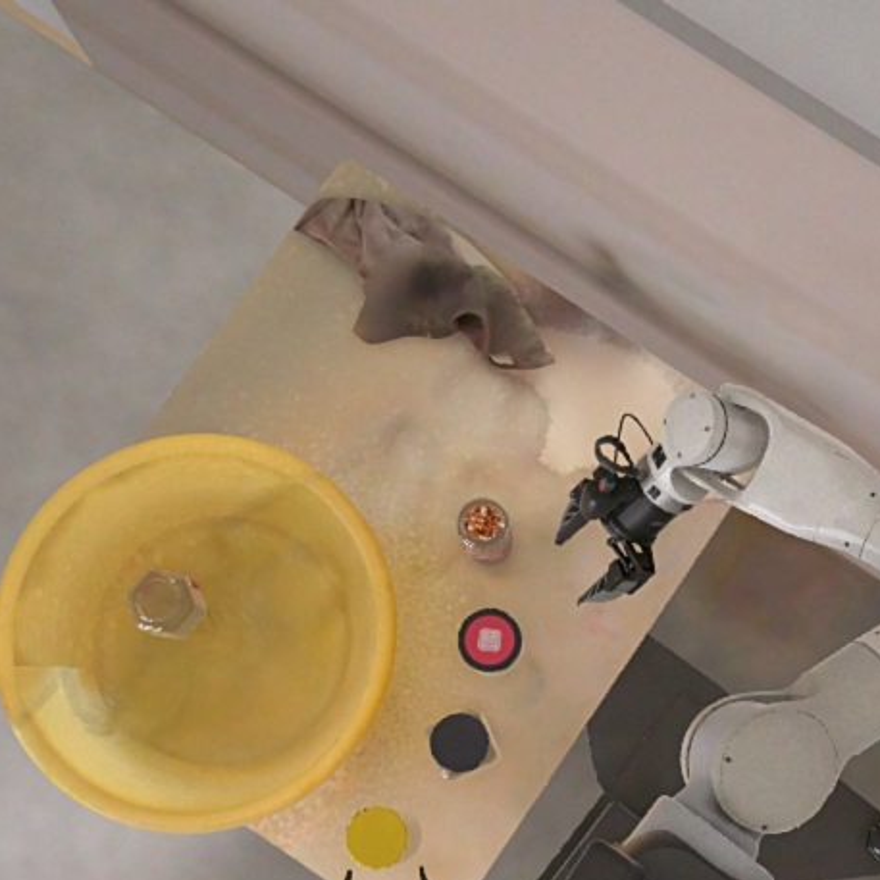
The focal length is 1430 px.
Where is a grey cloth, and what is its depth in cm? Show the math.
Pixel: (422, 257)
Edge pixels: (415, 336), (437, 221)
Size in pixels = sqrt((437 - 415)^2 + (336 - 221)^2) = 117 px
Actual size ≈ 15.6 cm
Depth = focal length * actual size / size in pixels = 1430 * 15.6 / 117 = 190.7 cm
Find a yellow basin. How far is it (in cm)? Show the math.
Pixel: (243, 707)
Edge pixels: (196, 433), (196, 833)
Size in pixels = 833 - 433 = 400 px
Actual size ≈ 48.0 cm
Depth = focal length * actual size / size in pixels = 1430 * 48.0 / 400 = 171.6 cm
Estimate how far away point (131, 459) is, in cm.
172.6
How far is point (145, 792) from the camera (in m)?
1.713
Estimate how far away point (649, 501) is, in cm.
152.0
